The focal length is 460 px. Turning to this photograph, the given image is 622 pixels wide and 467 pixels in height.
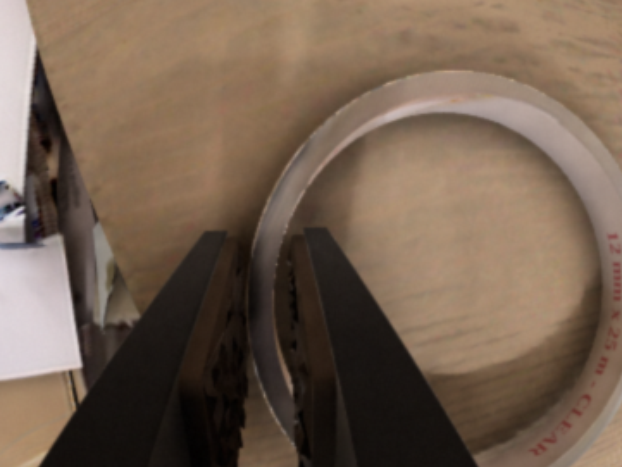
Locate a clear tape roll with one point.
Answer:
[512, 466]

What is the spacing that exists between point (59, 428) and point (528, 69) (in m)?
0.25

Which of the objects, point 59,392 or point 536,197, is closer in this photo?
point 536,197

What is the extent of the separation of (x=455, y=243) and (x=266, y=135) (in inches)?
1.73

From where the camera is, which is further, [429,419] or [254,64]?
[254,64]

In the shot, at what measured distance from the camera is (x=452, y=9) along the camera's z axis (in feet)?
0.32

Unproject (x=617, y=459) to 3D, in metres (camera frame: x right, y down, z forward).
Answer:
(0.086, 0.058, 0.097)

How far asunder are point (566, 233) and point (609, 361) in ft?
0.10

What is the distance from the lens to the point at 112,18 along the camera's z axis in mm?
92

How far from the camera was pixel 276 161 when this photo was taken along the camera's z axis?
0.09 m

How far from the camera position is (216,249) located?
6.7cm

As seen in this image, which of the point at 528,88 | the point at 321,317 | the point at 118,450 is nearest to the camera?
the point at 118,450

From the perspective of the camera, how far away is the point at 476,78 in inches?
3.09

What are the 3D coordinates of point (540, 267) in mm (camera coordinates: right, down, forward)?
(50, 6, 93)

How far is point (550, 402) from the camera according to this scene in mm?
94

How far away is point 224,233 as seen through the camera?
0.08 meters

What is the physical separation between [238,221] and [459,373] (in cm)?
5.6

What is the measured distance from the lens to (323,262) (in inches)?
2.39
